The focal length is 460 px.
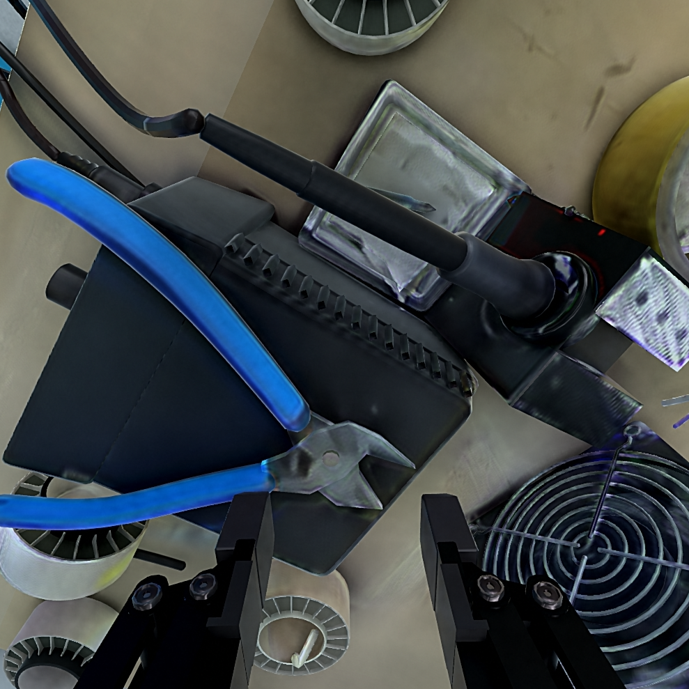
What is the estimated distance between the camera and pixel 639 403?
0.188 m

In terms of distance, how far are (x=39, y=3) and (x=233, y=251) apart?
0.108 m

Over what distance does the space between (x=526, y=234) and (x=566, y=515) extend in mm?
147

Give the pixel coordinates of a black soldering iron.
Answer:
[504,286]

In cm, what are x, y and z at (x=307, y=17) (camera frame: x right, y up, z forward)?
(-1.4, 12.7, 17.8)

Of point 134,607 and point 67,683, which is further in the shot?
point 67,683

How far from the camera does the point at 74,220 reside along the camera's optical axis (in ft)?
0.401

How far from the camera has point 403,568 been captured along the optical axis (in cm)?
30.0

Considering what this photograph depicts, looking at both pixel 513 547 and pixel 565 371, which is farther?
pixel 513 547

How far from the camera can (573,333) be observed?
159 mm

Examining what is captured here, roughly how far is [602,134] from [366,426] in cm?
16.7

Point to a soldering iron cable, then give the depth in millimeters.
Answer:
(171, 129), 108 millimeters

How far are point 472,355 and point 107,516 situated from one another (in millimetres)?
150

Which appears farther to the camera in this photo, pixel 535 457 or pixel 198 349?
pixel 535 457

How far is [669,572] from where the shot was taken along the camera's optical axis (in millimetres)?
198

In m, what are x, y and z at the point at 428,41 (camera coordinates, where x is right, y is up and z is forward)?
(0.035, 0.126, 0.192)

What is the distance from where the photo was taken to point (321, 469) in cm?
16.1

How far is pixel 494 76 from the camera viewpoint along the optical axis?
0.197 meters

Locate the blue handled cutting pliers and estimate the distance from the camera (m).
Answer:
(314, 454), 0.159 m

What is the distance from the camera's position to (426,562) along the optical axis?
0.357 feet
